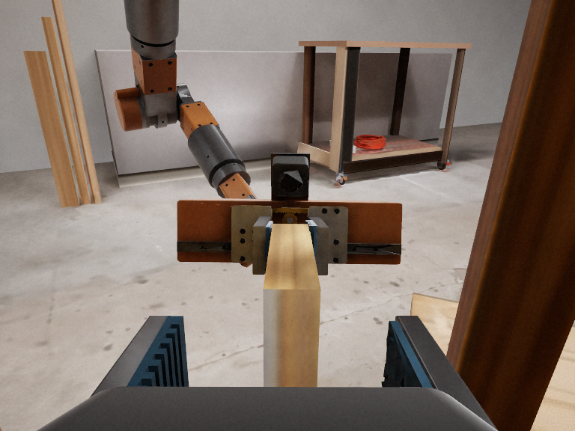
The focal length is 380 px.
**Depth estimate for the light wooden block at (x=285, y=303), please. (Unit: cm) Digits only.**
12.2

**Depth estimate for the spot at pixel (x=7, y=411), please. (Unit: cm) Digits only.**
94.4

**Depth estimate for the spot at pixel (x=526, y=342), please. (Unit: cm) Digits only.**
19.8

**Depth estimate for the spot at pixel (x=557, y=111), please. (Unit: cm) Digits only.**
15.6

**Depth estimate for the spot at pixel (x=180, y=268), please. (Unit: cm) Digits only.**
155.5

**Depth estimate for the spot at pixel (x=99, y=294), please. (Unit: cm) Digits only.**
138.5

